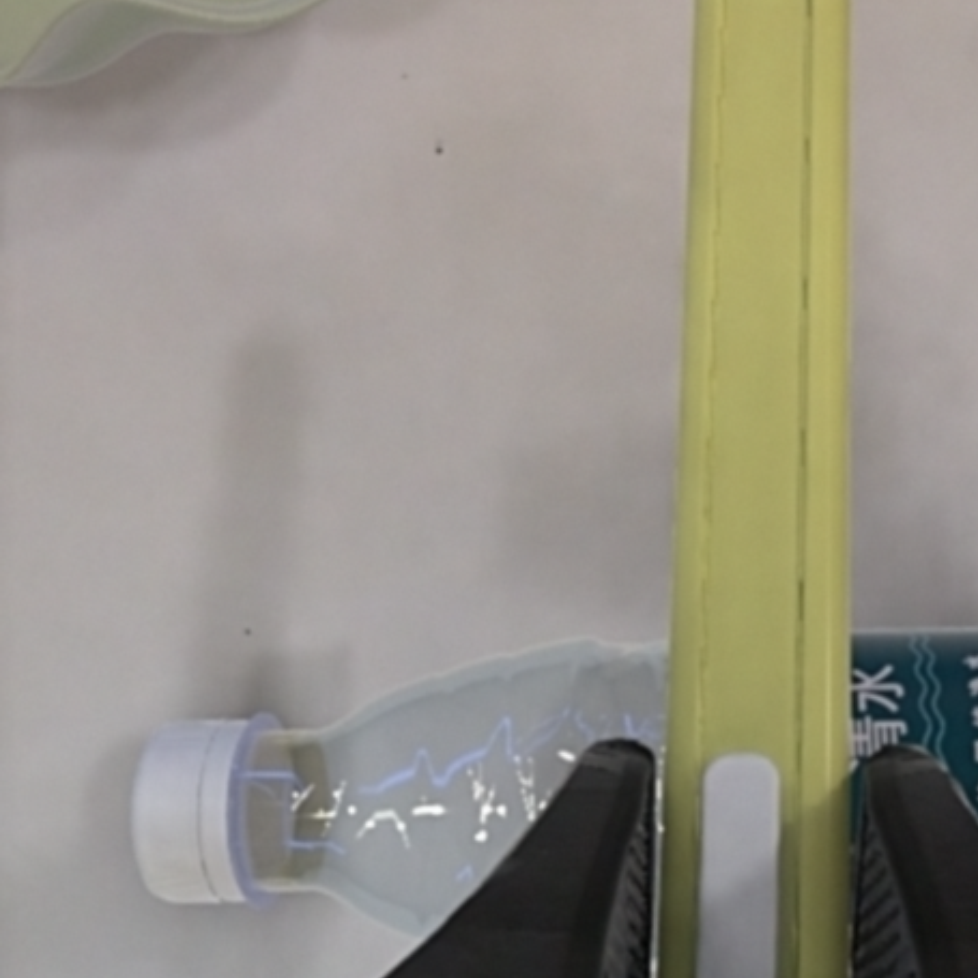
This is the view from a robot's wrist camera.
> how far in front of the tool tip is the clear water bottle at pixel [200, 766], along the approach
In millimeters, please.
Approx. 96 millimeters
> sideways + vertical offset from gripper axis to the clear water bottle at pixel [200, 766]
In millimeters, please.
Left by 89 millimeters, down by 54 millimeters
